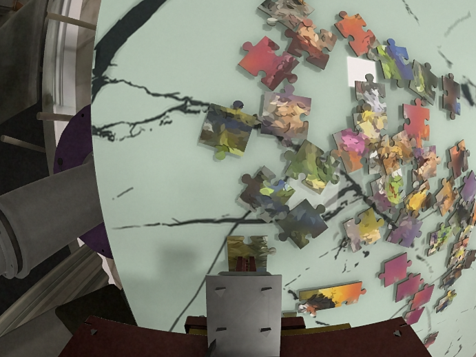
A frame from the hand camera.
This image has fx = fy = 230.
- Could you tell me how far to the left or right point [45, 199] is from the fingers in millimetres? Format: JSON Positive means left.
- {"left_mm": 381}
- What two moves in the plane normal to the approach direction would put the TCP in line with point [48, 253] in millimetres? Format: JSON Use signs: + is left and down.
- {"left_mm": 384, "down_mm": 84}
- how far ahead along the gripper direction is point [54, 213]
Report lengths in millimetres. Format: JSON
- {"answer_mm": 145}
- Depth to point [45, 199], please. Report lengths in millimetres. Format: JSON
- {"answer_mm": 304}
